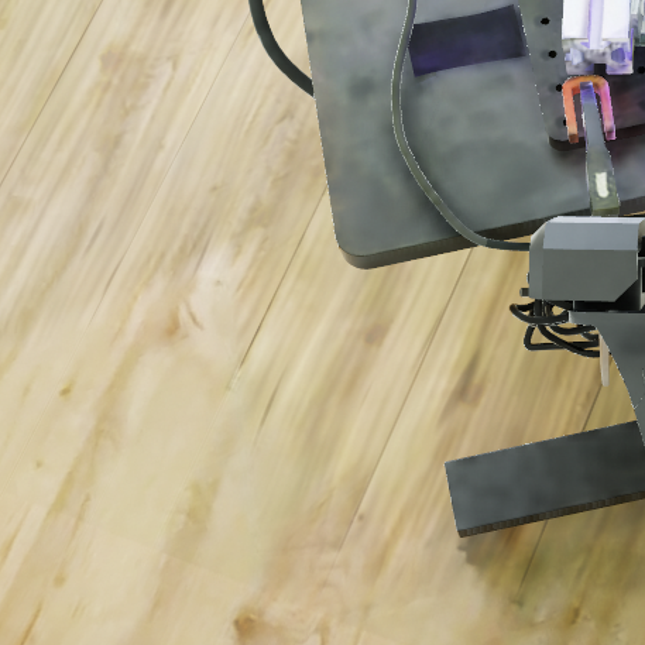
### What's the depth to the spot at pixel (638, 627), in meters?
1.81 metres

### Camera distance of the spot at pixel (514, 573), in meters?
1.86 metres

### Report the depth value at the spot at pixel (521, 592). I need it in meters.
1.85 metres

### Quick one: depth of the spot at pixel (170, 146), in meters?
2.16 metres

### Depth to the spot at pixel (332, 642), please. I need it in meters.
1.87 metres

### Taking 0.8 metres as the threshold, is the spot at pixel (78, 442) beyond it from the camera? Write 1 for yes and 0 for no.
1

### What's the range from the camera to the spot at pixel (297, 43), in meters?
2.18 metres

